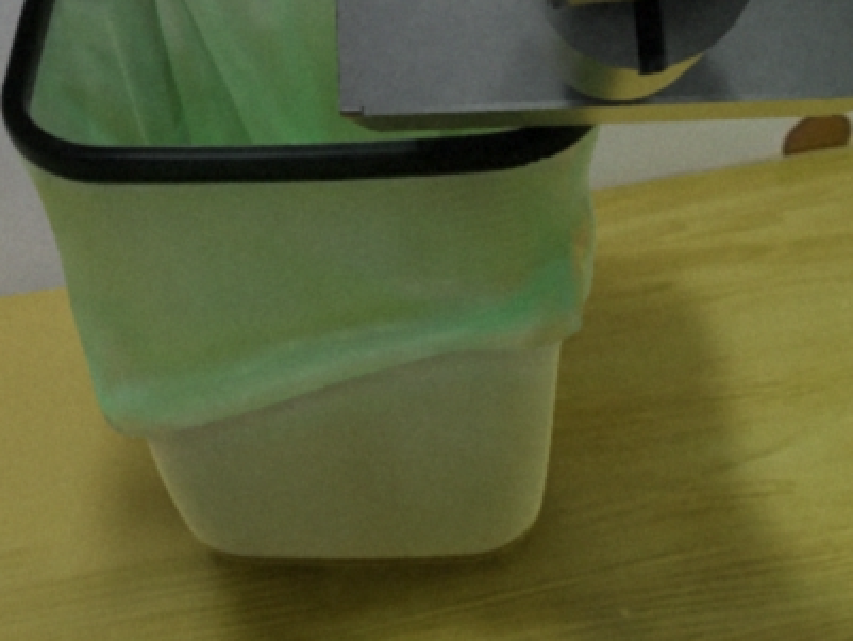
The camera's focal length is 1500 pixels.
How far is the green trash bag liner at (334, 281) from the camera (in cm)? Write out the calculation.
Physical span ≈ 19.9 cm
Opposite edges: (68, 293), (593, 270)
Span in pixels = √((593 - 68)² + (293 - 270)²) = 526 px
Depth = focal length × physical span / span in pixels = 1500 × 19.9 / 526 = 56.7 cm
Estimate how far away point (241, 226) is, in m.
0.53
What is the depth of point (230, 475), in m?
0.66
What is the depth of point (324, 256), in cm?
54.0
